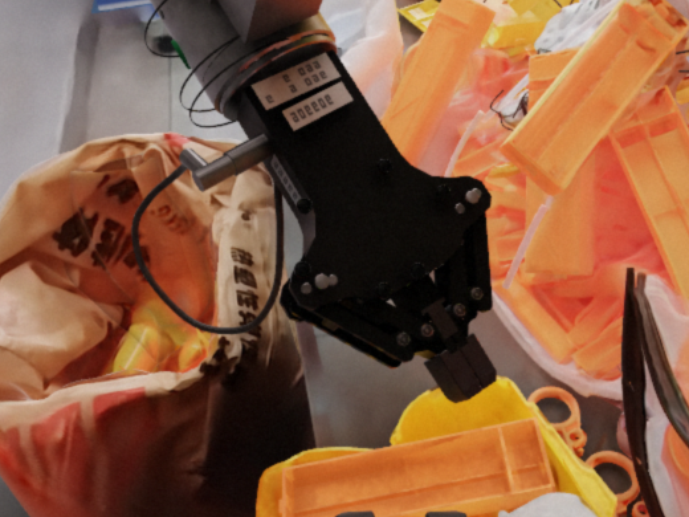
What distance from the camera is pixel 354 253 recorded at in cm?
30.0

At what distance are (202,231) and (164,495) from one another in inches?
11.89

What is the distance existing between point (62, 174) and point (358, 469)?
660mm

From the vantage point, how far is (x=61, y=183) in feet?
2.97

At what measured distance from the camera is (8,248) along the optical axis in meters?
0.91

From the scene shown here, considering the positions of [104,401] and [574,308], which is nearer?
[574,308]

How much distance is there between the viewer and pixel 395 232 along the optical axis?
306 mm

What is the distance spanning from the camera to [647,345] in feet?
1.06

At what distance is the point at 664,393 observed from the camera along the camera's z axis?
0.31m

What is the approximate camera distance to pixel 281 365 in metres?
0.68

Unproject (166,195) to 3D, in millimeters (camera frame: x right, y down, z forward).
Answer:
(-197, -70, 893)

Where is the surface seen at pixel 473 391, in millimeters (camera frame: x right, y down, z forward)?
(48, 49, 300)

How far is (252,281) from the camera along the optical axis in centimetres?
68.9

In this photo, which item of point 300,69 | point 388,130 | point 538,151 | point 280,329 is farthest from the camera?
point 280,329

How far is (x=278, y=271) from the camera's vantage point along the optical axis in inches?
13.55

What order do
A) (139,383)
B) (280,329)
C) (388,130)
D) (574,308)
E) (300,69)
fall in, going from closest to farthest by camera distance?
(300,69) < (574,308) < (388,130) < (139,383) < (280,329)

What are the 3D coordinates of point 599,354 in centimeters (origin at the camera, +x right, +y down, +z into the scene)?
(11.7, 4.4, 37.2)

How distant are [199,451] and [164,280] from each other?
0.34m

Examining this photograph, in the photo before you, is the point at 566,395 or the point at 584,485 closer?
the point at 584,485

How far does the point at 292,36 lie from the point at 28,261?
28.20 inches

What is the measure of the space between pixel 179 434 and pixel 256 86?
1.356 feet

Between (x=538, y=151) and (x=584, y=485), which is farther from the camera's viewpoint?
(x=538, y=151)
